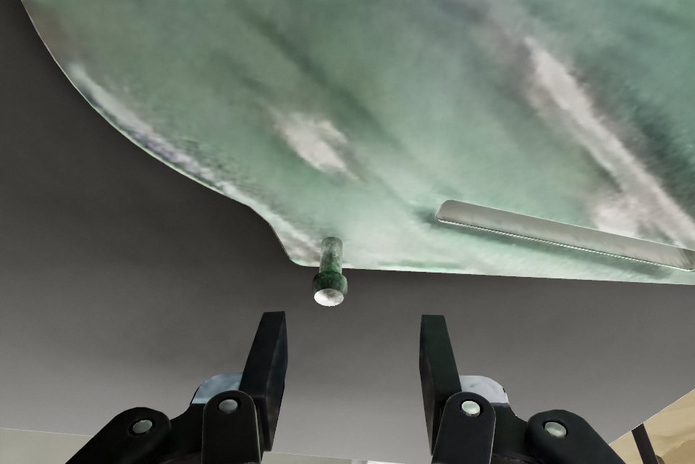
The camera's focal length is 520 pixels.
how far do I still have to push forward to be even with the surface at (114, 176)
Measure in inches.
~1.3in.
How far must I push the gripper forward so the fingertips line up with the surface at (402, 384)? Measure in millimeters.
~91mm.
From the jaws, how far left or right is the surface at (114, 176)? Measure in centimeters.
Left 8.3cm.
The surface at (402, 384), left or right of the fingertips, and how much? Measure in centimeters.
Right 2.3cm.
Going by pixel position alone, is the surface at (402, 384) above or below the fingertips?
Below.
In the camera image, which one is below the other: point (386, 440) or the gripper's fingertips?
Point (386, 440).
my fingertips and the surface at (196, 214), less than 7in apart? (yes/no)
Yes.
